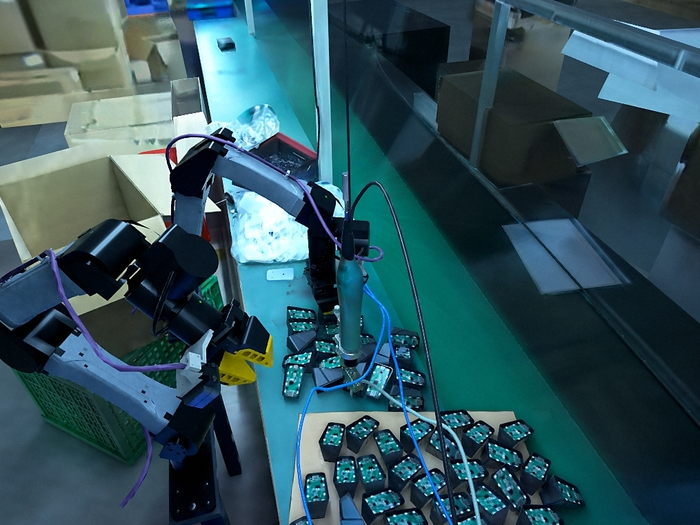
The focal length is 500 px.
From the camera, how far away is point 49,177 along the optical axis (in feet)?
5.373

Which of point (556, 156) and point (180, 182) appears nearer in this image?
point (180, 182)

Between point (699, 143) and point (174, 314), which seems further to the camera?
point (699, 143)

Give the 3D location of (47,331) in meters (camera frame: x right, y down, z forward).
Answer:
(-0.438, 0.100, 0.726)

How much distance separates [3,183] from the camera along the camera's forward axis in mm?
1576

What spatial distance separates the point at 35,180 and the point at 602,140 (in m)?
1.760

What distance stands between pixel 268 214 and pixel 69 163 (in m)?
0.802

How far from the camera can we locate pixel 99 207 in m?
1.787

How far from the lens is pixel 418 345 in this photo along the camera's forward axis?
1.098 meters

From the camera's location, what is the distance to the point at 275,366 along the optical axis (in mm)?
1070

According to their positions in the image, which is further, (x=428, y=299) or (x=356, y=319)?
(x=428, y=299)

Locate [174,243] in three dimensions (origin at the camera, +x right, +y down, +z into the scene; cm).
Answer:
(-19.4, -2.1, 55.4)

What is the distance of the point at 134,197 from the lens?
163.8cm

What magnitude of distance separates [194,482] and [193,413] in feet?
0.462

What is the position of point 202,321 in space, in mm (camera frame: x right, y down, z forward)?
(-183, 73, 621)

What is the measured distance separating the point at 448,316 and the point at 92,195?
131.6 centimetres

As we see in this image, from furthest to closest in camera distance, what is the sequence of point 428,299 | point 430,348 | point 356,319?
point 428,299 → point 430,348 → point 356,319

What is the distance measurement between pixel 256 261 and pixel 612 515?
956 mm

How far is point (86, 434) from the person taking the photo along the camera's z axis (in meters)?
1.726

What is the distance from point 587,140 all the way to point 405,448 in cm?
108.2

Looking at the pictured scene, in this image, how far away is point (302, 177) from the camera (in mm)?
1609

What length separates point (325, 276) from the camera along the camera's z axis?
1.060 metres

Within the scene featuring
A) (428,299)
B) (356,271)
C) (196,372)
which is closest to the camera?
(196,372)
